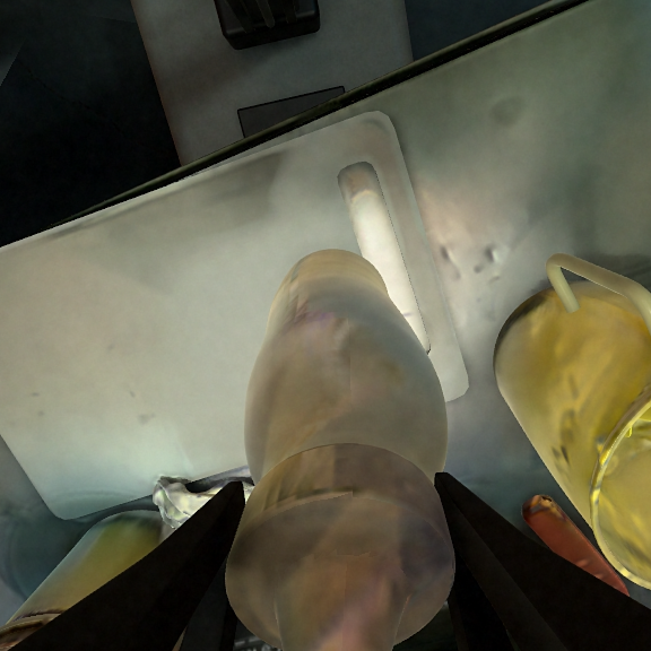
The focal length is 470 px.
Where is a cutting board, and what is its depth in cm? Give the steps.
Position in the image: (129, 357)
Opposite edges: (147, 193), (238, 466)
Size in the image = sqrt((238 - 147)**2 + (466 - 193)**2) = 288 px
Physical size ~ 19.9 cm
Distance from the camera = focal length * physical size / size in the image = 470 * 19.9 / 288 = 32.5 cm
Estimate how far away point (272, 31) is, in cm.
76.0
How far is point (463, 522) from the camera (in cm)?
8.5
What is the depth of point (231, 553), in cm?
8.6
